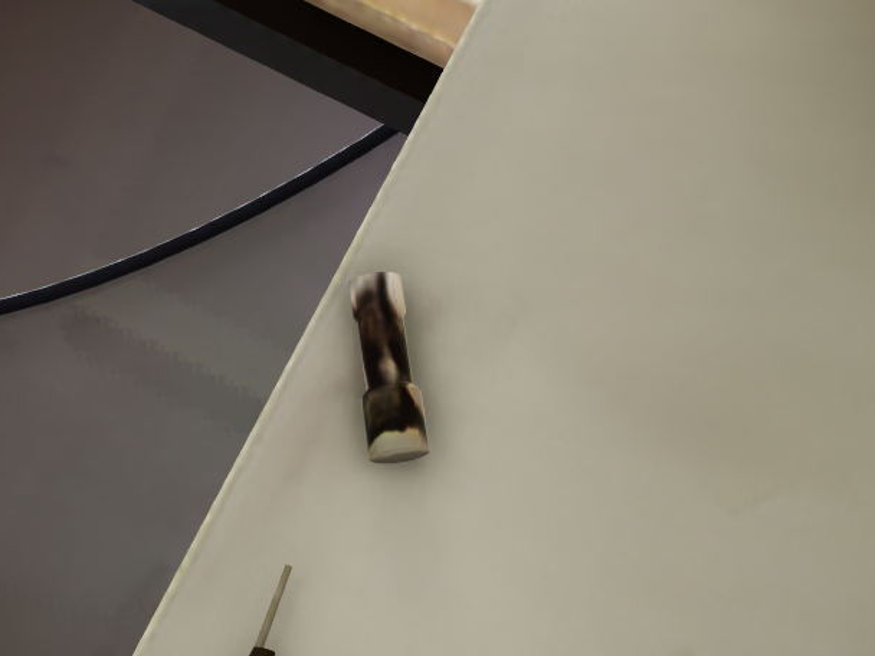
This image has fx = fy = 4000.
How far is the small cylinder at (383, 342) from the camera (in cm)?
77.9
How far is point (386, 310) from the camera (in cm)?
77.9
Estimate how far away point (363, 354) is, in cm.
78.0
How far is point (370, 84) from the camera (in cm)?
97.3
